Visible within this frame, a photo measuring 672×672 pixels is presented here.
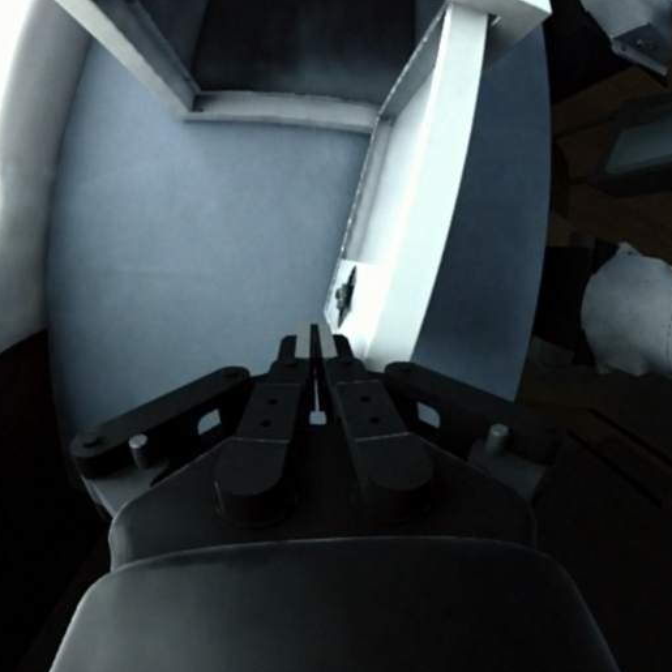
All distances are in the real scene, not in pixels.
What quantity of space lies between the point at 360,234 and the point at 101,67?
1.238 ft

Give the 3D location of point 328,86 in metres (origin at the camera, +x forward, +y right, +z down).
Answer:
(0.314, -0.003, -0.259)

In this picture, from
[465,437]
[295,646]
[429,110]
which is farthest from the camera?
[429,110]

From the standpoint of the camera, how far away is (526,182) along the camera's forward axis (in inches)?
14.13

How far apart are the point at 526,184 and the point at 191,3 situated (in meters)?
0.425

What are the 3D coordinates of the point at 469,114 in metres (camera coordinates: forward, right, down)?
(0.126, 0.059, -0.092)

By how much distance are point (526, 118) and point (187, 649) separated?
49.3cm

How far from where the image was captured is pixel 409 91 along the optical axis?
24.1cm

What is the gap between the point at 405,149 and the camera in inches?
9.50

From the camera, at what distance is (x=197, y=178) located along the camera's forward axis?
0.328 meters

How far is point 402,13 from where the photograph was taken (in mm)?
295

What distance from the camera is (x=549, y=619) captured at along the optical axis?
0.067 ft

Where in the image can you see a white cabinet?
[240, 21]

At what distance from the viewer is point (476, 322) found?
0.393 meters

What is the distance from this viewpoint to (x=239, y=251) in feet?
1.153

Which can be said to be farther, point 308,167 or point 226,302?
point 226,302

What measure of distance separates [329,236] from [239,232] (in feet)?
0.303

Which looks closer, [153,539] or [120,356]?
[153,539]
